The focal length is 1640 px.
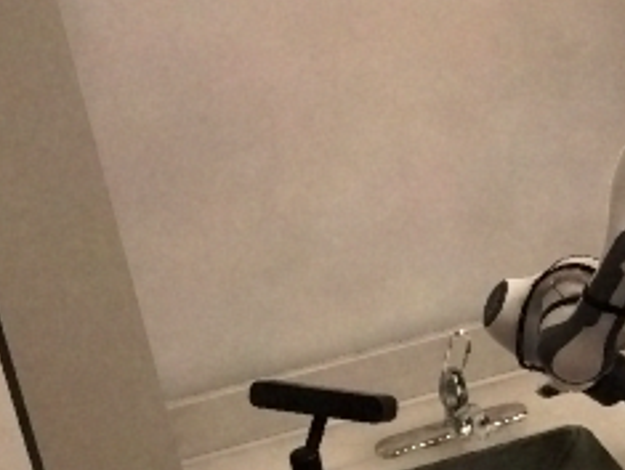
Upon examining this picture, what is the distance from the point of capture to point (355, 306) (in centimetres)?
261.2

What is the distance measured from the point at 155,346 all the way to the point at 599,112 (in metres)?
0.791

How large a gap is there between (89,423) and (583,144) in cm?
114.9

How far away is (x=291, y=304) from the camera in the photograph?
8.488ft

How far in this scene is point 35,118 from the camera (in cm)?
161.9

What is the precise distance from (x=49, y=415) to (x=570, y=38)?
46.06 inches

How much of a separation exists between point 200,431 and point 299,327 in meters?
0.228

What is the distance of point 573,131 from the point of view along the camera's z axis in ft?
8.505

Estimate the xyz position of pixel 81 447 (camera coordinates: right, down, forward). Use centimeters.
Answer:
(-24.6, 22.6, 174.2)

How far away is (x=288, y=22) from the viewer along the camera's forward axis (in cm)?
244.0

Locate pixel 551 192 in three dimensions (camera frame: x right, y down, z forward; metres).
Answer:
(0.384, -0.068, 2.619)

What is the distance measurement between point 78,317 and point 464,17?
1.016 meters

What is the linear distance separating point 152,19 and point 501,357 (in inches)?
31.16

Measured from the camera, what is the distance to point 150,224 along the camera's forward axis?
2.496 m

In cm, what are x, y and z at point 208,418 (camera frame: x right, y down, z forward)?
(-16.5, 29.1, 259.8)

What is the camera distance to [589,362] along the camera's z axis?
6.665 feet

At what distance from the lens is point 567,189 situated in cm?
262.4

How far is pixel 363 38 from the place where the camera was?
247.1cm
